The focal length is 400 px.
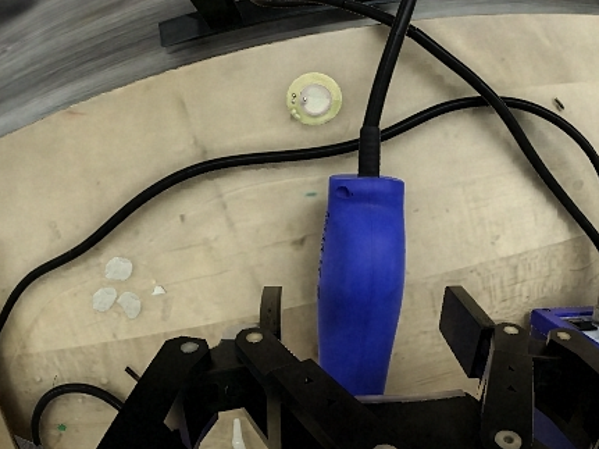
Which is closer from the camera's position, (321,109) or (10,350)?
(321,109)

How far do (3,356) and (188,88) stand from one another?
0.218 meters

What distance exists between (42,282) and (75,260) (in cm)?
3.1

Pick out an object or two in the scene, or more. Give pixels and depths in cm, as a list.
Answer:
- heat gun (360,273): 14.9 cm

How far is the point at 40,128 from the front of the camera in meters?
0.197

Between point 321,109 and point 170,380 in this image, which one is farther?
point 321,109

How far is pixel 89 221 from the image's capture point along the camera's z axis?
8.04 inches

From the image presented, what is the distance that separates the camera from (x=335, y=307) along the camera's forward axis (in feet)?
0.524

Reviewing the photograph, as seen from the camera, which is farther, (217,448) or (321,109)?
(217,448)

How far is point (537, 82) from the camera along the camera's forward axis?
0.192 metres

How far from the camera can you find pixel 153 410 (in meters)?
0.080

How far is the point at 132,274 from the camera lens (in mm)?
208

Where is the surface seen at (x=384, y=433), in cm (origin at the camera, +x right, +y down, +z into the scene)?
(1.6, 4.0, 7.0)

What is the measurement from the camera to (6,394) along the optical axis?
0.221 metres

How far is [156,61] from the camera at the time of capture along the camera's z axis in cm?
108.3

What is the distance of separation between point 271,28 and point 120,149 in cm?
101.7

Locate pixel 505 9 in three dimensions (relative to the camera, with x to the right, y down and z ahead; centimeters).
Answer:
(64.9, -69.6, 104.9)

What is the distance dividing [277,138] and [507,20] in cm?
14.8
